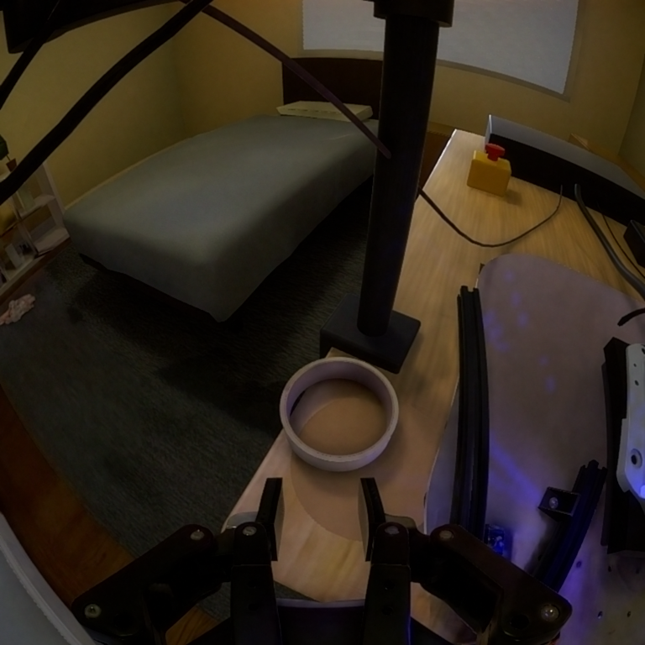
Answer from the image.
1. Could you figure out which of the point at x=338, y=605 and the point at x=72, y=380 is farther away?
the point at x=72, y=380
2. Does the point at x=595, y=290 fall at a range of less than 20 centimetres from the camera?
no
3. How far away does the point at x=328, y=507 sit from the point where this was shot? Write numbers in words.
twenty centimetres
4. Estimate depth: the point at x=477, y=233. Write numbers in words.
forty-three centimetres
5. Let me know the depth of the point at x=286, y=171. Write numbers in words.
one hundred twenty-four centimetres
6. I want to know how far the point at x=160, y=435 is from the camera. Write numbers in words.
one hundred three centimetres
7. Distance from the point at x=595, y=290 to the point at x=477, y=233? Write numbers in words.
twenty centimetres
